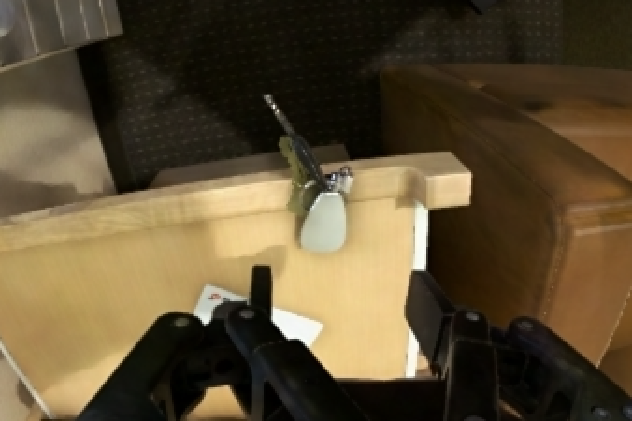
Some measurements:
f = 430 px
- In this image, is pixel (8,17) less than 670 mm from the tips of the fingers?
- yes
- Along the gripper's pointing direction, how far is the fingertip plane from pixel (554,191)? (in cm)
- 10.4 cm.
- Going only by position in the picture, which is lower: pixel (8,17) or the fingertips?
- The fingertips.
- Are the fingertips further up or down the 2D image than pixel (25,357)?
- Up.
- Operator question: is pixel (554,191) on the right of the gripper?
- yes
